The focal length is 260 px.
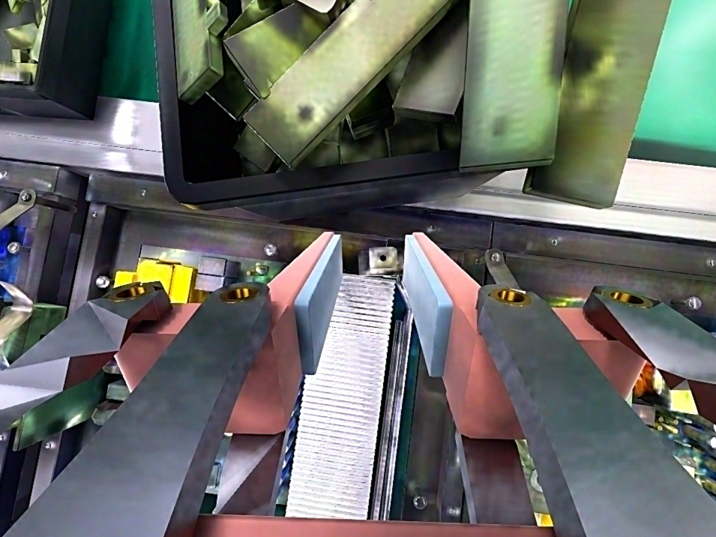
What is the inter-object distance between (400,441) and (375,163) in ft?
0.616

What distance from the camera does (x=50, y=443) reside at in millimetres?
188

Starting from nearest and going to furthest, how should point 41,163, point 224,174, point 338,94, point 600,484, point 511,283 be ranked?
1. point 600,484
2. point 338,94
3. point 224,174
4. point 511,283
5. point 41,163

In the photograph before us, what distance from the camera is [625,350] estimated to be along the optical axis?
0.039m

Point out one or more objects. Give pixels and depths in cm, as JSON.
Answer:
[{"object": "long green bar", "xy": [519, 50], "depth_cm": 7.8}]

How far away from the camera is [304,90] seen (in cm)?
9.0

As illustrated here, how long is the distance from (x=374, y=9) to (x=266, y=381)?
0.116 m

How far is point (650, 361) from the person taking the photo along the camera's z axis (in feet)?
0.102

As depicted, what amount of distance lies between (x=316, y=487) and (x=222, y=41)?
0.221m

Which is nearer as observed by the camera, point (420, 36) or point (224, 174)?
point (420, 36)

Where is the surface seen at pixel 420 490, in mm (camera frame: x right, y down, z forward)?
(44, 157, 179)

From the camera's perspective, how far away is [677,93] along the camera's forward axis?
18.3 cm

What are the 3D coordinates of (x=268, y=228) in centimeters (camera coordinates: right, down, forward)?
(-6.9, -3.1, 20.6)

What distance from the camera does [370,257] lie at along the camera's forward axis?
14.6 centimetres

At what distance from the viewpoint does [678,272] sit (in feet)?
0.568

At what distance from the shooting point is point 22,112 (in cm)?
20.2

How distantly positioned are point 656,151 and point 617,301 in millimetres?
237

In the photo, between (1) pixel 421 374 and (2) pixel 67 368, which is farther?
(1) pixel 421 374
